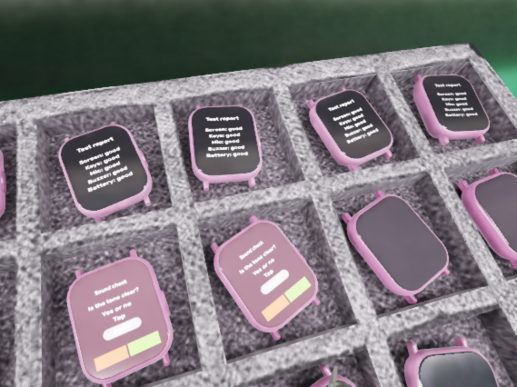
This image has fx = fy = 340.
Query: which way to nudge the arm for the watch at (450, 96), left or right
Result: Right.
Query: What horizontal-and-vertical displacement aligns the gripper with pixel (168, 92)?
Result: 2.5 cm left, 6.5 cm up.
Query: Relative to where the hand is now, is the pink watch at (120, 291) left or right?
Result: Left.
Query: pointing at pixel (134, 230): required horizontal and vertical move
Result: 3.6 cm left, 0.9 cm up.
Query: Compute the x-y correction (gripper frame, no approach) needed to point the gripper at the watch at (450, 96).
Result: 14.8 cm right, 6.0 cm up.
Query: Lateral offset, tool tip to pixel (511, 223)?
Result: 15.6 cm right.
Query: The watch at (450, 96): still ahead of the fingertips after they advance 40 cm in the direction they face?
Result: No.
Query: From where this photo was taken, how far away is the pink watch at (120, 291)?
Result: 14.4 cm.
